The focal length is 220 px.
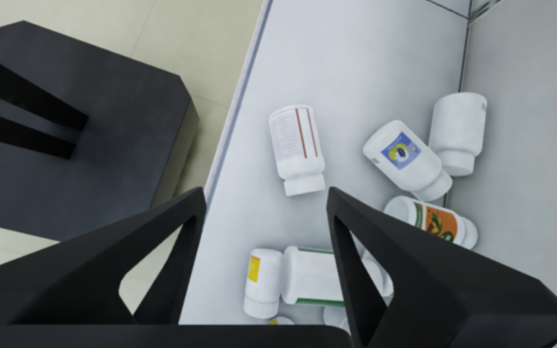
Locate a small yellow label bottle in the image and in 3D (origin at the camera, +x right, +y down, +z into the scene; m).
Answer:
(271, 264), at (-0.007, 0.081, 0.200)

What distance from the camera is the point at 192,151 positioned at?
98.3 centimetres

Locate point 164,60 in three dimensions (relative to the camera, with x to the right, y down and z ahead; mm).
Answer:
(-517, -516, 1009)

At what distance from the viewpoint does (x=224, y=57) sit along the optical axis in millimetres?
1067

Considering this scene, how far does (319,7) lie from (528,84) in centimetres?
24.2

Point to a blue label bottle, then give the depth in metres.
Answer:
[416,171], 0.229 metres

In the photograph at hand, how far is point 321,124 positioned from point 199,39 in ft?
3.488

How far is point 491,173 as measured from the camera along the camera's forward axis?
0.796 ft

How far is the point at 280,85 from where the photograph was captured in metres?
0.260

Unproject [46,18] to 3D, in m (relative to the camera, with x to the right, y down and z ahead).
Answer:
(-0.979, -0.656, 0.932)

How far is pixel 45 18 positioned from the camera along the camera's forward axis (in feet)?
3.055

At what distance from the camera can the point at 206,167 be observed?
98.7cm

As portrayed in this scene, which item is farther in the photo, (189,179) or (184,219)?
(189,179)

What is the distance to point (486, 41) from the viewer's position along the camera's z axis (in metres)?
0.295

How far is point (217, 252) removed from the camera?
0.224 m

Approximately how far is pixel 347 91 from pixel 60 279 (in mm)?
293

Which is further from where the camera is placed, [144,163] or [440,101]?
[144,163]

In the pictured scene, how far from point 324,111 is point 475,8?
0.946 ft

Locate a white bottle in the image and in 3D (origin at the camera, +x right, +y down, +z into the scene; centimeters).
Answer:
(290, 156), at (1.1, -1.6, 20.7)
